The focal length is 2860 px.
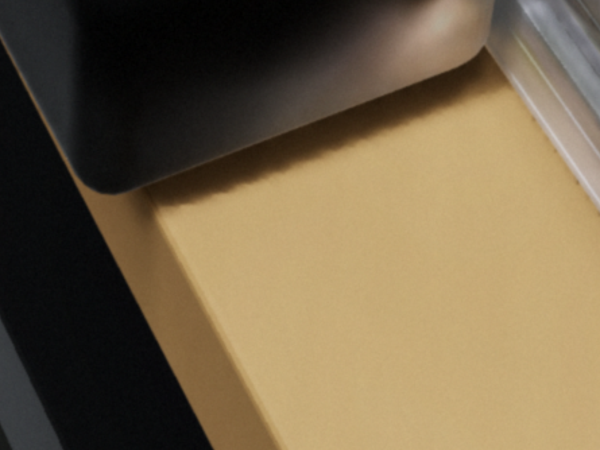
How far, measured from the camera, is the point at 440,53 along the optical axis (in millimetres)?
380

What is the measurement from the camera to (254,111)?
370mm

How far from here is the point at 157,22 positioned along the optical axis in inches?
13.73

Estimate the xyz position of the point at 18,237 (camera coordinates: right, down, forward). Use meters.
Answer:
(-0.102, 0.005, 1.039)

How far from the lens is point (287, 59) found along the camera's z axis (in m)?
0.366

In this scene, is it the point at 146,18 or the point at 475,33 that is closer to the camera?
the point at 146,18

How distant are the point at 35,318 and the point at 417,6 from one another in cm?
65.6

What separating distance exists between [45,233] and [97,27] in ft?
2.287

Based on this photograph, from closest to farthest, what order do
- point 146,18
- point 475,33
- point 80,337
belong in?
point 146,18
point 475,33
point 80,337

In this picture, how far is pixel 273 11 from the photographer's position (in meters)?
0.358

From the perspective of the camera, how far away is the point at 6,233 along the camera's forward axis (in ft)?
3.413

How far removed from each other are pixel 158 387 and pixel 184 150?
0.632m

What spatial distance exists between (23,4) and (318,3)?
39 mm

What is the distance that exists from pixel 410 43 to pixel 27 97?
718 millimetres

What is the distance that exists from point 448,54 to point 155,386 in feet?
2.047

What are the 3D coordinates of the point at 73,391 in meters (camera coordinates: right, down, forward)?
(-0.078, 0.058, 0.994)

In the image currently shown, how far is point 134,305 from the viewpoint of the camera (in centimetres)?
101.9

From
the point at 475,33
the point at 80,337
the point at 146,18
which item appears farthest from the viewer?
the point at 80,337

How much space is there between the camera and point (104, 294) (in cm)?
102.2

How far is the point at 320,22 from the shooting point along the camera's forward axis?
0.364 metres

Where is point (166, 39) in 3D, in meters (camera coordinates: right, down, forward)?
(-0.016, -0.023, 0.352)
